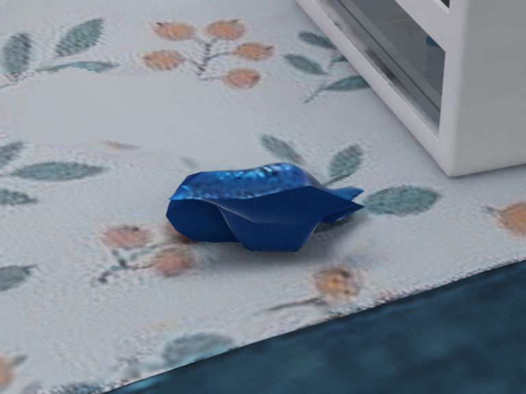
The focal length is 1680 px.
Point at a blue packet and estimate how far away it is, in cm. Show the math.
Position in the image: (213, 209)
Endpoints: (168, 205), (362, 208)
Size in the image = √((362 − 168)² + (208 − 205)²) = 194 px
Real size ≈ 8.1 cm
Distance from the camera = focal length × real size ÷ size in the image = 1680 × 8.1 ÷ 194 = 70.1 cm
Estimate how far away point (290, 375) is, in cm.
63.9
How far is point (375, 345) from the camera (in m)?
0.66
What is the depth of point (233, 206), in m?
0.68
